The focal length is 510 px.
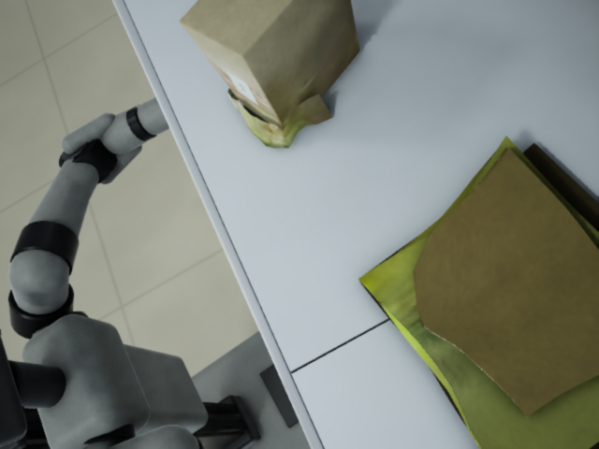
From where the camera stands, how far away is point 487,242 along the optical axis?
0.440 meters

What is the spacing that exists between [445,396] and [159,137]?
2227mm

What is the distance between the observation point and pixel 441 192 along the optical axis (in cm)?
50.7

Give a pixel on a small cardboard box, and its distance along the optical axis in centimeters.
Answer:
[264,77], 48.0 centimeters

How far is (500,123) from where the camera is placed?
516 millimetres

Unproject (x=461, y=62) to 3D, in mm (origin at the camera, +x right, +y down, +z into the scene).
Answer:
(175, -175, 551)

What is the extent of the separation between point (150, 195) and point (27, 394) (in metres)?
1.732

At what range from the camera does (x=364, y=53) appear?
1.933 ft

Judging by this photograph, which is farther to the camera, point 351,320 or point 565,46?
point 565,46

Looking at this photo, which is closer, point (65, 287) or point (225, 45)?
point (225, 45)

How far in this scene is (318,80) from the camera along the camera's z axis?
0.555 metres

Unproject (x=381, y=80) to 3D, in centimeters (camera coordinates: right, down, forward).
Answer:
(9.1, -16.0, 57.0)

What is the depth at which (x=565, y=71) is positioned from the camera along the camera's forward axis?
0.516 meters

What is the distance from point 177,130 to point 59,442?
0.474 metres

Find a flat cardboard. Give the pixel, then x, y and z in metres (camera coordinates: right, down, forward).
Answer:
(525, 311), at (0.182, 0.070, 0.412)

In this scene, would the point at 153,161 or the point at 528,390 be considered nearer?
the point at 528,390

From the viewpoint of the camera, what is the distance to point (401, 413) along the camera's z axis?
448 millimetres

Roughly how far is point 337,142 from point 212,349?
160.6 centimetres

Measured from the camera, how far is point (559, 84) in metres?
0.513
